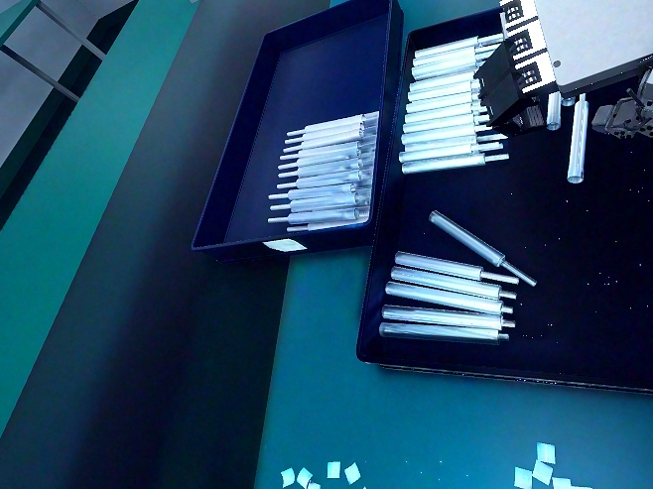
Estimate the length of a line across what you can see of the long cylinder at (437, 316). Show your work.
Physical size ≈ 14.8 cm
Opposite edges: (382, 312), (514, 323)
Size in the image = sqrt((514 - 382)^2 + (323 - 312)^2) = 132 px
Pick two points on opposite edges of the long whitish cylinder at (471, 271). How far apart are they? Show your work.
Physical size ≈ 14.9 cm
Opposite edges: (395, 256), (518, 281)
Size in the image = sqrt((518 - 395)^2 + (281 - 256)^2) = 126 px
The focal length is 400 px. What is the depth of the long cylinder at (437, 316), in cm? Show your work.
Distance = focal length * physical size / size in the image = 400 * 14.8 / 132 = 44.8 cm
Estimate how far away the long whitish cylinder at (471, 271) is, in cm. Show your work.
Distance = focal length * physical size / size in the image = 400 * 14.9 / 126 = 47.3 cm
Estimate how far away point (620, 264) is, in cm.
40.4
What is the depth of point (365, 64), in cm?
75.6
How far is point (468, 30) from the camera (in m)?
0.64
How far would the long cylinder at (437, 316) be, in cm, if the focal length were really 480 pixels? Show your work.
Distance = focal length * physical size / size in the image = 480 * 14.8 / 132 = 53.8 cm
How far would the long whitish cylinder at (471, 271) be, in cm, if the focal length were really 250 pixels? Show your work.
Distance = focal length * physical size / size in the image = 250 * 14.9 / 126 = 29.6 cm
